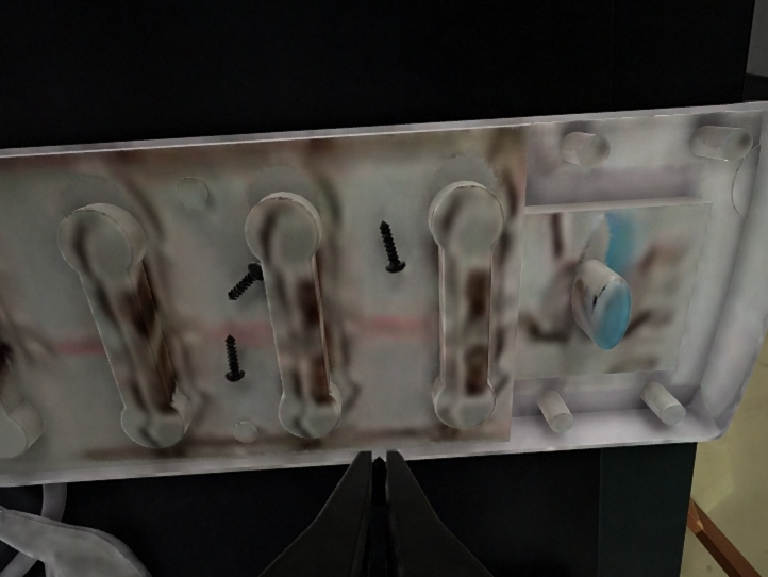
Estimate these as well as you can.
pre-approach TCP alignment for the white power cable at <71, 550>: left: 9.9 centimetres, down: 5.1 centimetres
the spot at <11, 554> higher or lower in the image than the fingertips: lower
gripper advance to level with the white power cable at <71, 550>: 2.0 centimetres
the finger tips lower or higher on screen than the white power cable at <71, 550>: higher
